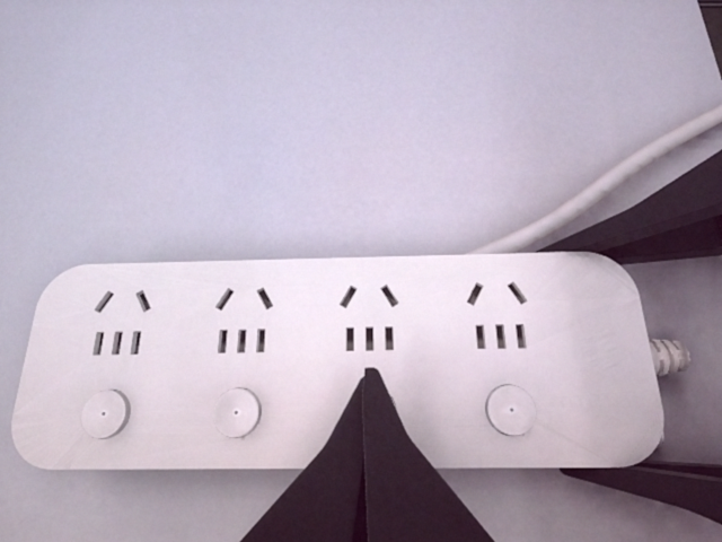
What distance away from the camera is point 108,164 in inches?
8.01

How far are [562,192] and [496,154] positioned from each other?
3.3 cm

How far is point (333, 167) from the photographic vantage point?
0.646 feet

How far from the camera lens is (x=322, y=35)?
220mm

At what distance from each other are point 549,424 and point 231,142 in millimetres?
173

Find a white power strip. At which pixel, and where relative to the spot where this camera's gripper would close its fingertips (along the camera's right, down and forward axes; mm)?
(448, 366), offset (25, -1, 25)

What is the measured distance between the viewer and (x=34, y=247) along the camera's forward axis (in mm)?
192

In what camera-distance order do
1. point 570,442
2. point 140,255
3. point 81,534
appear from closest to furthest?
point 570,442
point 81,534
point 140,255

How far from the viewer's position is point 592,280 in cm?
14.4

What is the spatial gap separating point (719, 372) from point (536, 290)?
0.276ft

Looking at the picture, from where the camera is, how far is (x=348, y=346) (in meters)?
0.145

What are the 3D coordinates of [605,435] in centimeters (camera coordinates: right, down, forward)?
(7.3, 4.9, 13.0)

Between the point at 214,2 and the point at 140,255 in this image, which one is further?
the point at 214,2

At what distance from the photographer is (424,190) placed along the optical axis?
191 millimetres

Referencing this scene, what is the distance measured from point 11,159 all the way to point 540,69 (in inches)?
10.01

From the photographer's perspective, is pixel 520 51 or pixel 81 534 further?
pixel 520 51

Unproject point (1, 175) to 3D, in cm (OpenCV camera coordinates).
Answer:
(-16.8, -4.5, 20.4)

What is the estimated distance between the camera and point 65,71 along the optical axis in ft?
0.726
